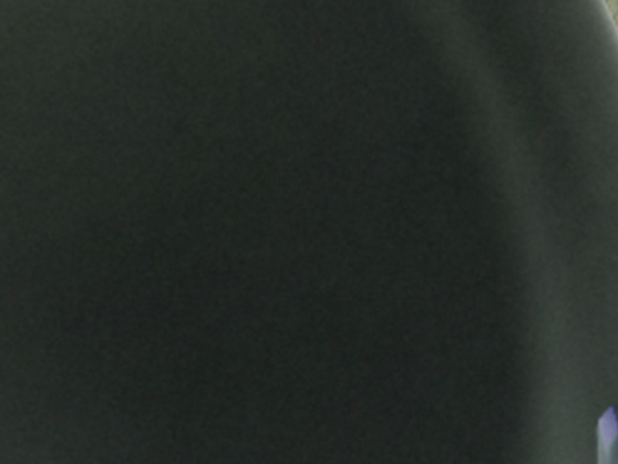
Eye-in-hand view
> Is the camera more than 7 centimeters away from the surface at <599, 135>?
Yes
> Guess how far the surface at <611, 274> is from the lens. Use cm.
17.1 centimeters
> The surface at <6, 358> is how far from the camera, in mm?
214 millimeters
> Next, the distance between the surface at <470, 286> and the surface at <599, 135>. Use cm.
2.7 centimeters
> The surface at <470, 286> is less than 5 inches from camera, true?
No
